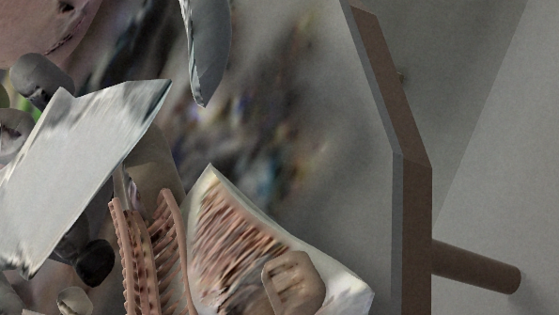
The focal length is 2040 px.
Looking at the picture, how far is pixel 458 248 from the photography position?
224.7 cm

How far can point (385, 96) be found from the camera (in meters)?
1.395

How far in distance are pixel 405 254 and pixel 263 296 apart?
0.102 m

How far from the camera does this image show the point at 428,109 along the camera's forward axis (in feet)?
8.211

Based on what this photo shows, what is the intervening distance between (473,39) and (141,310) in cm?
118.0

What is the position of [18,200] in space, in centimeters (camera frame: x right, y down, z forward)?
(-19.5, 3.2, 153.0)

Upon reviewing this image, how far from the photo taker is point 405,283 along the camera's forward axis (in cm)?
133.0

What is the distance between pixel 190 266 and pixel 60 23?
1.131 ft

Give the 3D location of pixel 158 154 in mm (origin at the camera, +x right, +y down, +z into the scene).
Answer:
(-84, -2, 1421)

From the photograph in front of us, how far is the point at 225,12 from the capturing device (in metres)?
1.399

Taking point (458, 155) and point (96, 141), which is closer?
point (96, 141)

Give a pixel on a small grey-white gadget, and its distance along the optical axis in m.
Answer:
(71, 311), 1.461 m

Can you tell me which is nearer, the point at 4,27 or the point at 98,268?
the point at 98,268

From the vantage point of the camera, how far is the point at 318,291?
1.267m

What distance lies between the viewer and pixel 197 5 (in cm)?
140.5

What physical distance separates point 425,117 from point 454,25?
11.7cm

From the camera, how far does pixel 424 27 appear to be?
2.549 metres

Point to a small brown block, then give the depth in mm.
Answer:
[294,307], 1267 mm

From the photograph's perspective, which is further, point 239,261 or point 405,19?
point 405,19
